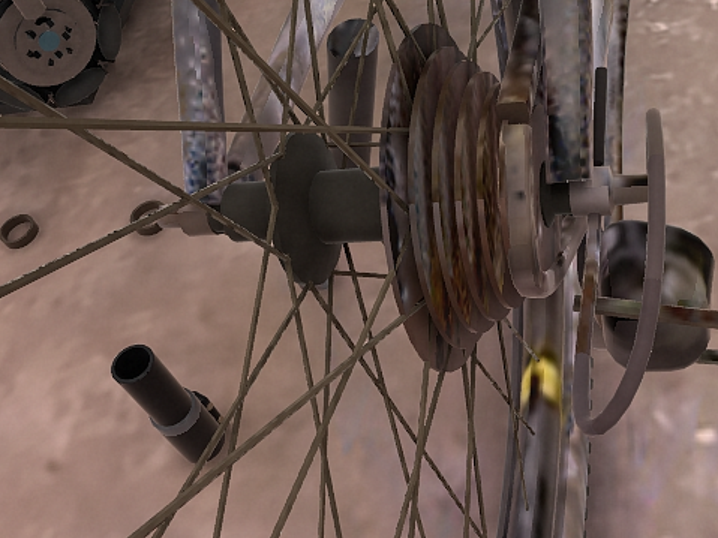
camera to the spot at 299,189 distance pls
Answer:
301 millimeters
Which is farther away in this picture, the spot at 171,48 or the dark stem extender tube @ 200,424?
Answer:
The spot at 171,48
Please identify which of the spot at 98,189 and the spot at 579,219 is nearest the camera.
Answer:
The spot at 579,219
